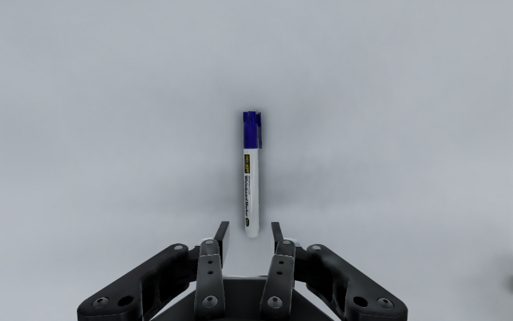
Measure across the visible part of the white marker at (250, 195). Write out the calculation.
Real span ≈ 9.2 cm
Endpoints: (250, 149), (251, 237)
Span in the image = √((251 - 250)² + (237 - 149)²) = 88 px
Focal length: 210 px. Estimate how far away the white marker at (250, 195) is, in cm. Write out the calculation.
Depth = focal length · real span / span in the image = 210 · 9.2 / 88 = 22.0 cm
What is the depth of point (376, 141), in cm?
22.3
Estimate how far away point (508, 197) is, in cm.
22.8
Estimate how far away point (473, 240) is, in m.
0.232
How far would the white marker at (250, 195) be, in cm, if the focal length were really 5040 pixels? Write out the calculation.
Depth = focal length · real span / span in the image = 5040 · 9.2 / 88 = 526.9 cm
